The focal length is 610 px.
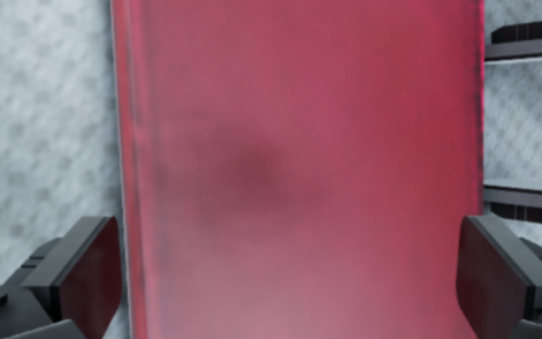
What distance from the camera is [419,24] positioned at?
0.720 ft

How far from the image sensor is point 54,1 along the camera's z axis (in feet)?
0.543

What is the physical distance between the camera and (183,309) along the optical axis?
0.588 ft

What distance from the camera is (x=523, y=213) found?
0.239m

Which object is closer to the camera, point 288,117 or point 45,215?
point 45,215

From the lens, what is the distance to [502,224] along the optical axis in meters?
0.129

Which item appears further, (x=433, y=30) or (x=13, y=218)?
(x=433, y=30)

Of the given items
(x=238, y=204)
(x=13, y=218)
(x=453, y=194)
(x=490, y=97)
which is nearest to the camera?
(x=13, y=218)

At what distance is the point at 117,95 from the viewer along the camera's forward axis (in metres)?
0.169

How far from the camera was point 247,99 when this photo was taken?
0.607 feet

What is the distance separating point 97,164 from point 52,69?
2.9 centimetres

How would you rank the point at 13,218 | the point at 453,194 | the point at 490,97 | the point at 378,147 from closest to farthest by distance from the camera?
the point at 13,218
the point at 378,147
the point at 453,194
the point at 490,97

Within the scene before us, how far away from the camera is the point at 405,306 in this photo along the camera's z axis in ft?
0.744

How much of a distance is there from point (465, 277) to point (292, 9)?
0.325 feet

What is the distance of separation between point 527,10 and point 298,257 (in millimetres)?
160

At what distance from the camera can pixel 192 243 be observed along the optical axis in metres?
0.179

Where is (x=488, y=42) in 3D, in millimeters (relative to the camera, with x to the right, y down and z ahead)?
(92, -54, 258)

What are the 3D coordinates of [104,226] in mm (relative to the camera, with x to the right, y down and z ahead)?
(-35, 12, 129)

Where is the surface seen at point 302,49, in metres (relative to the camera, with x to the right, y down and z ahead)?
(0.010, -0.038, 0.194)

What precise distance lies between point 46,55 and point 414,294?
15.2 cm

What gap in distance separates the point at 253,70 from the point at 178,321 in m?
0.077

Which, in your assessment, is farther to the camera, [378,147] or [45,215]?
[378,147]

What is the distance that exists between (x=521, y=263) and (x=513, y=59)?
14.3 centimetres
